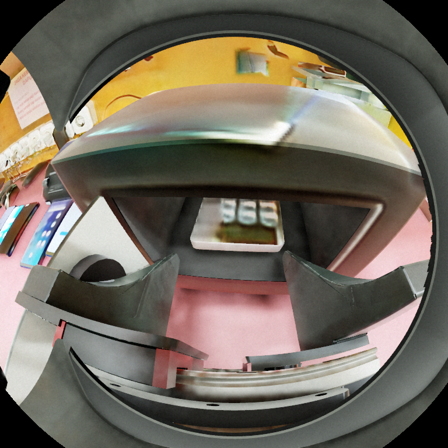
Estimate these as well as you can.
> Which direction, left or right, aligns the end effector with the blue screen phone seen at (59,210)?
left
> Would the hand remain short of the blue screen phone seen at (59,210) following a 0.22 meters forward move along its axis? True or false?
False.
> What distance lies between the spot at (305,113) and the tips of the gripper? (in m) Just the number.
0.109
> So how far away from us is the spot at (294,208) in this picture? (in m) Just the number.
0.203
